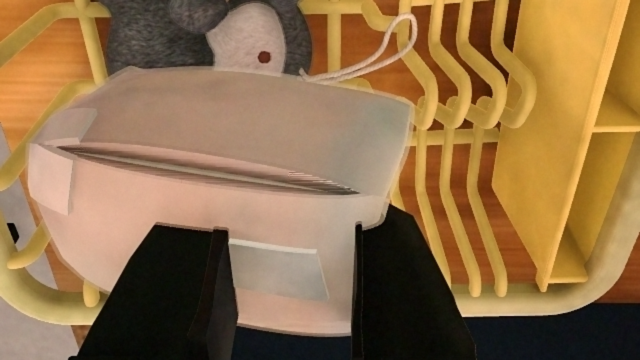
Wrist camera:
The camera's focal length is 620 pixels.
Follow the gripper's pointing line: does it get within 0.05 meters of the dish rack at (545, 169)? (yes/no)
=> No.
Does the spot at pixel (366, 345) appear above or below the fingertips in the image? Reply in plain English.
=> The spot at pixel (366, 345) appears below the fingertips in the image.
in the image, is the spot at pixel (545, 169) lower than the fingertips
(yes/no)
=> No.
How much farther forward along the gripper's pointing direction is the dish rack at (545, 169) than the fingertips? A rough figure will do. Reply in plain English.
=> In the gripper's forward direction, the gap from the tips to the dish rack at (545, 169) measures 0.05 meters.
